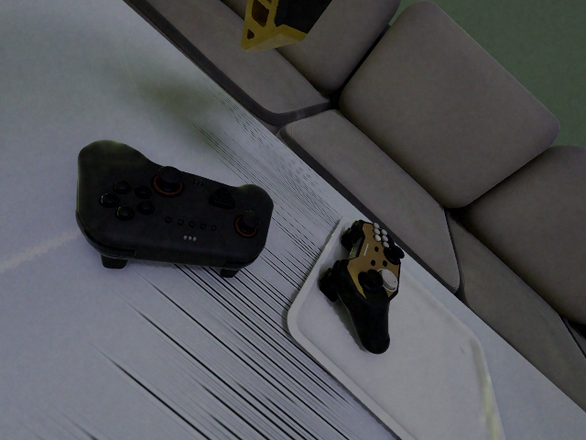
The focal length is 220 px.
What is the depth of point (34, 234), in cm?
14.4
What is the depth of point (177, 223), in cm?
15.5
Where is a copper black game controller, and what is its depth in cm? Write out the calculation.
Location: (359, 288)
Edge pixels: (320, 278), (398, 291)
Size in the image = √((398 − 320)² + (291 − 278)²) = 79 px
Actual size ≈ 8.1 cm
Depth = focal length × actual size ÷ size in the image = 220 × 8.1 ÷ 79 = 22.6 cm
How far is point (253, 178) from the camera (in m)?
0.296
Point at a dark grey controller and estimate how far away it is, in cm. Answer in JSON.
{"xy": [146, 195], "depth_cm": 15.0}
